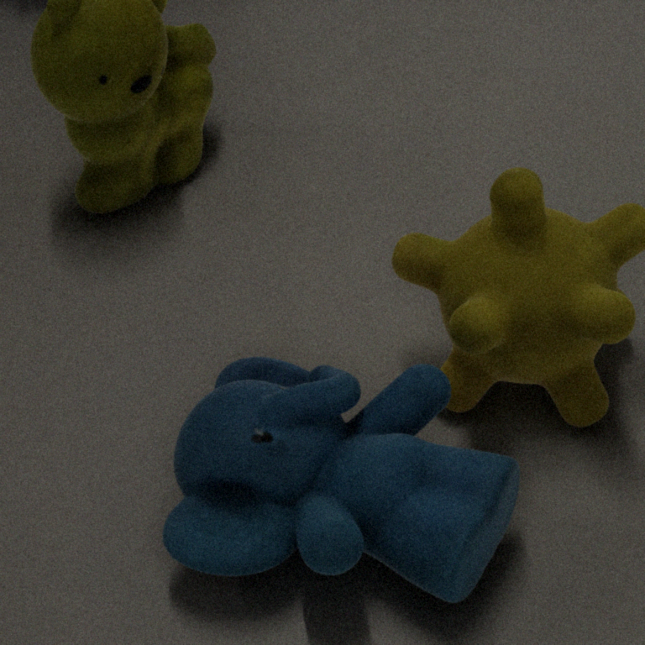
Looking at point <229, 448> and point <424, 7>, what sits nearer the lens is point <229, 448>.
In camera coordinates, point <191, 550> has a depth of 537 mm.
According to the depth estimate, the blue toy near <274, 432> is 546 mm from the camera.
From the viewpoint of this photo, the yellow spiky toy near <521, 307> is 571 mm away.
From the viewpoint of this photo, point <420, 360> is 620 mm away.
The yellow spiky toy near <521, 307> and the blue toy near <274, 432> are 77 mm apart.
